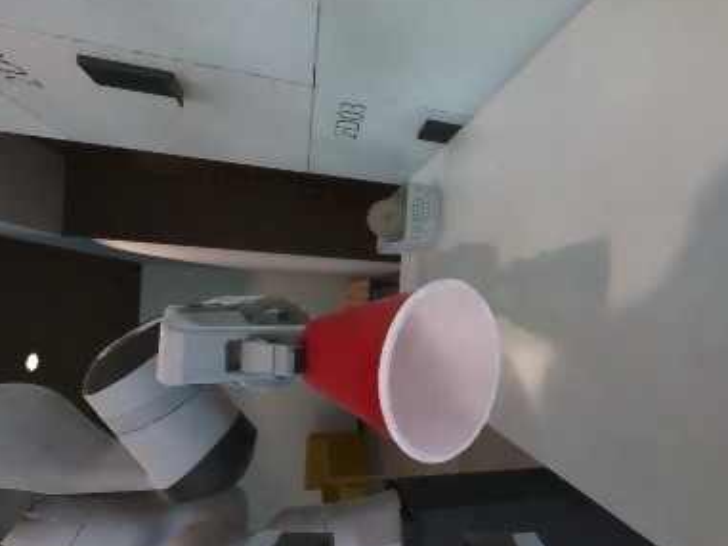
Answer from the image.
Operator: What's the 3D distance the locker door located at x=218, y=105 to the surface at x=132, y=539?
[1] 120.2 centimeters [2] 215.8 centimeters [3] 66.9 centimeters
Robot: [3]
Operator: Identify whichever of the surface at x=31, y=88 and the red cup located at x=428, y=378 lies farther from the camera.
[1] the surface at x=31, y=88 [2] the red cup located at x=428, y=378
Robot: [1]
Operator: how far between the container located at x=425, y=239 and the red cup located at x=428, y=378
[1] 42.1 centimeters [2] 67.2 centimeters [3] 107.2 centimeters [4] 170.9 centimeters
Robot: [1]
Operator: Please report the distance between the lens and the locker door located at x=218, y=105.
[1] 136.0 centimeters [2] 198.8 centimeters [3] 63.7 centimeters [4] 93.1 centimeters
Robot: [3]
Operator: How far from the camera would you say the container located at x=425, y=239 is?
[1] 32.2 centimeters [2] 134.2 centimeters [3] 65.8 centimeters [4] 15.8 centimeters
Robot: [3]
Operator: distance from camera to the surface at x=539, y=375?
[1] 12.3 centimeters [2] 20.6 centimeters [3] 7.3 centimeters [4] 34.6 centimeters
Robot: [4]
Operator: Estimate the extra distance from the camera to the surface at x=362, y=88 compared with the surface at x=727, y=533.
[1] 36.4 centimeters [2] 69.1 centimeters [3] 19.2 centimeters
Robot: [1]
